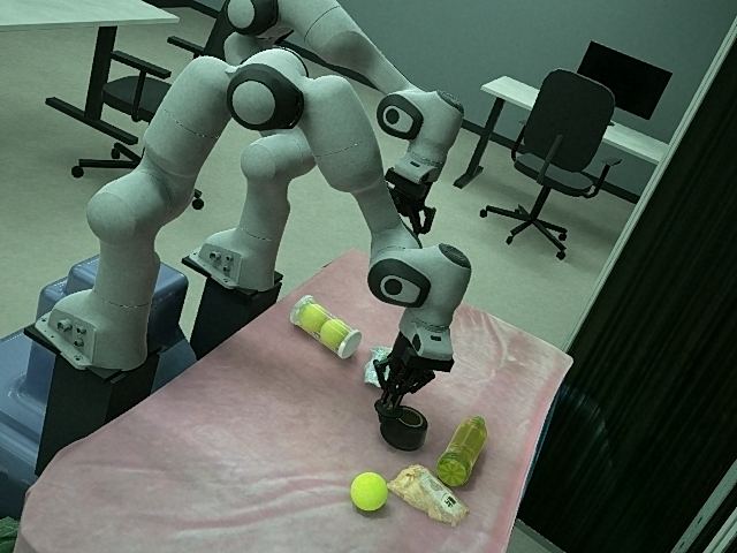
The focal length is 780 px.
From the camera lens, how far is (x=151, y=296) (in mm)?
1487

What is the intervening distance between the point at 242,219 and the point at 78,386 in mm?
571

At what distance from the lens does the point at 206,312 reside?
1.985 m

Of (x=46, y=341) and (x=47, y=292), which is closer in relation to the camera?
(x=46, y=341)

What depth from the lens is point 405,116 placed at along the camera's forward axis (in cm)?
162.9

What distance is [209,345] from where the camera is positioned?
2013mm

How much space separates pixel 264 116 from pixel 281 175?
56.6 centimetres

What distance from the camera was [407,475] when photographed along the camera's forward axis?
4.885 ft

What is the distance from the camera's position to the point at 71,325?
4.895ft

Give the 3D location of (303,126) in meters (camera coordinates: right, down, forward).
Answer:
(-0.105, -0.243, 1.263)

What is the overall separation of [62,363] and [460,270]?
79.3 centimetres

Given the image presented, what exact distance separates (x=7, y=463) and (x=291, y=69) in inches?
43.22

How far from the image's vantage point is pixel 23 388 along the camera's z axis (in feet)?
6.119

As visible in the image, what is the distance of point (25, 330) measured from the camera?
4.963 ft

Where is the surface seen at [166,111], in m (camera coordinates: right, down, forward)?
(-0.332, -0.272, 1.282)

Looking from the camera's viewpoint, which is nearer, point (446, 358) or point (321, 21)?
point (446, 358)

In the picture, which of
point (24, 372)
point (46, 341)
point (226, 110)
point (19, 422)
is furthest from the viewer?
point (24, 372)
